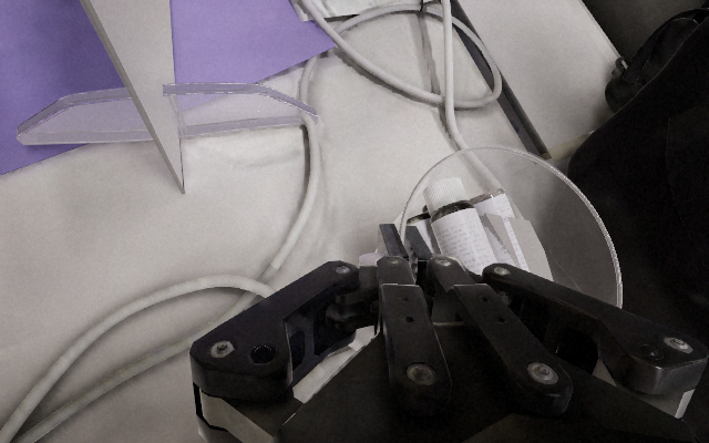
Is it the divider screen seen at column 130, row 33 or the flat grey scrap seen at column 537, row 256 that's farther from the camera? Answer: flat grey scrap
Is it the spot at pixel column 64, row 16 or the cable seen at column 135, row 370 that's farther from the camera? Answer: spot at pixel column 64, row 16
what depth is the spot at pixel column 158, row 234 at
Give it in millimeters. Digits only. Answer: 261
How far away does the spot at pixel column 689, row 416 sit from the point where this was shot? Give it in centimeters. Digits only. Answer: 25
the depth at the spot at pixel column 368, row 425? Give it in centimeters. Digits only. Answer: 7
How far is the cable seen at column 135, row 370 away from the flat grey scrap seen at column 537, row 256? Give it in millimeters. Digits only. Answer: 250
